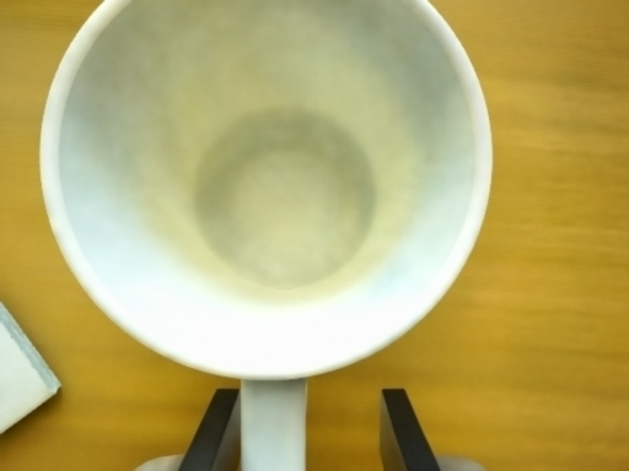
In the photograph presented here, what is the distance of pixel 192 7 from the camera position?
0.293 ft

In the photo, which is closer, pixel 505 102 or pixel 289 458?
pixel 289 458

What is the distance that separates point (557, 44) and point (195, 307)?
0.194 m

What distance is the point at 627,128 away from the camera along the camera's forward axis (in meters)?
0.174

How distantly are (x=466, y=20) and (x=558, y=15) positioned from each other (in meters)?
0.043

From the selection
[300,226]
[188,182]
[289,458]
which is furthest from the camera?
[300,226]

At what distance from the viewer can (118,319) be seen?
77 mm

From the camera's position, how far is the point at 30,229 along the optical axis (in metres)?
0.166

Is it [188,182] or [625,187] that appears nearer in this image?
[188,182]

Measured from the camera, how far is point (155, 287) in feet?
0.295

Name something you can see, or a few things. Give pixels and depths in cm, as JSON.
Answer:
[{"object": "white cup", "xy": [355, 204], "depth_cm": 16.1}]

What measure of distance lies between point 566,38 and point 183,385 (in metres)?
0.234

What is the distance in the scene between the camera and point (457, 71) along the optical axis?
82 mm

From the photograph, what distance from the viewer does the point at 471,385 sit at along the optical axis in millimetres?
169

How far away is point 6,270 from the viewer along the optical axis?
0.165 meters

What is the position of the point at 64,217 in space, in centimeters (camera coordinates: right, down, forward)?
(-5.2, -0.4, 7.8)

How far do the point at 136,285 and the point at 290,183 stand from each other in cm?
9.0

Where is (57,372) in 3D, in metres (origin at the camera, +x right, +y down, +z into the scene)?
(-0.111, 0.059, 0.164)
